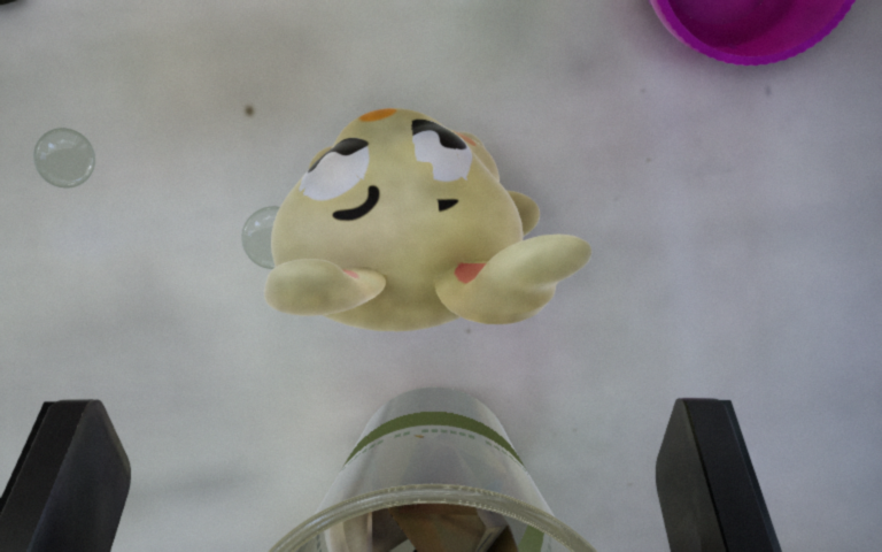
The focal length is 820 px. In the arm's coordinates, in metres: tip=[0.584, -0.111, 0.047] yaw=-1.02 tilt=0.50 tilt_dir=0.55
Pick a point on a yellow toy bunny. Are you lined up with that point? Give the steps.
Yellow toy bunny: at (410, 211)
Going straight down, the gripper lands at: (406, 300)
Gap right in the image ≈ 0.002 m
Gap up in the image ≈ 0.020 m
Image right, in the arm's axes = (cos(yaw), sin(yaw)) = (cos(-1.02), sin(-1.02)) = (0.523, -0.852)
Image up, in the arm's axes = (-sin(yaw), cos(yaw)) = (0.852, 0.523)
Move = gap right × image right + gap up × image up = 0.002 × (0.523, -0.852) + 0.020 × (0.852, 0.523) = (0.018, 0.009) m
New position = tip + move = (0.584, -0.111) + (0.018, 0.009) = (0.602, -0.102) m
Distance to move = √(0.018² + 0.009²) = 0.02012 m
Lined up (within 0.02 m)? 0.02012 ≥ 0.02, so no
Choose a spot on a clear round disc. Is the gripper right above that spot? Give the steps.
Clear round disc: at (74, 153)
Going straight down, the gripper lands at: (406, 300)
Gap right in the image ≈ -0.109 m
Gap up in the image ≈ 0.023 m
Image right, in the arm's axes = (cos(yaw), sin(yaw)) = (cos(-1.02), sin(-1.02)) = (0.523, -0.852)
Image up, in the arm's axes = (-sin(yaw), cos(yaw)) = (0.852, 0.523)
Move = gap right × image right + gap up × image up = -0.109 × (0.523, -0.852) + 0.023 × (0.852, 0.523) = (-0.037, 0.105) m
New position = tip + move = (0.584, -0.111) + (-0.037, 0.105) = (0.547, -0.006) m
Distance to move = √((-0.037)² + 0.105²) = 0.111 m
Lined up (within 0.02 m)? 0.111 ≥ 0.02, so no
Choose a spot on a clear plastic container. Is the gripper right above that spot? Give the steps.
Clear plastic container: at (464, 450)
Going straight down, the gripper lands at: (406, 300)
Gap right in the image ≈ 0.014 m
Gap up in the image ≈ -0.050 m
Image right, in the arm's axes = (cos(yaw), sin(yaw)) = (cos(-1.02), sin(-1.02)) = (0.523, -0.852)
Image up, in the arm's axes = (-sin(yaw), cos(yaw)) = (0.852, 0.523)
Move = gap right × image right + gap up × image up = 0.014 × (0.523, -0.852) + (-0.050) × (0.852, 0.523) = (-0.035, -0.038) m
New position = tip + move = (0.584, -0.111) + (-0.035, -0.038) = (0.549, -0.149) m
Distance to move = √((-0.035)² + (-0.038)²) = 0.052 m
Lined up (within 0.02 m)? 0.052 ≥ 0.02, so no
